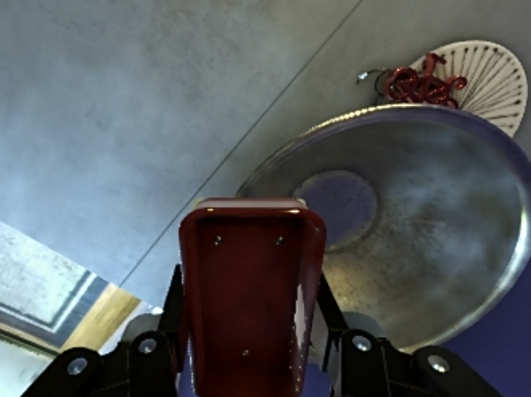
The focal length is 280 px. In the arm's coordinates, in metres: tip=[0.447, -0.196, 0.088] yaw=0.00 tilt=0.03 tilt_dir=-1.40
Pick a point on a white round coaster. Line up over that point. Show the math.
White round coaster: at (483, 61)
Where the gripper would land: (241, 206)
Error right in the picture ≈ 0.160 m
Error up in the picture ≈ 0.090 m
Picture right, in the arm's axes = (cos(yaw), sin(yaw)) = (cos(0.00), sin(0.00)) = (1.000, 0.000)
Picture up, in the arm's axes = (-sin(yaw), cos(yaw)) = (0.000, 1.000)
Move = error right * picture right + error up * picture up = 0.160 * (1.000, 0.000) + 0.090 * (0.000, 1.000) = (0.160, 0.090) m
Target = tip + move = (0.447, -0.196) + (0.160, 0.090) = (0.607, -0.106) m
Length of the move = sqrt(0.160^2 + 0.090^2) = 0.184 m
Already lined up (within 0.02 m)? 0.184 >= 0.02, so no
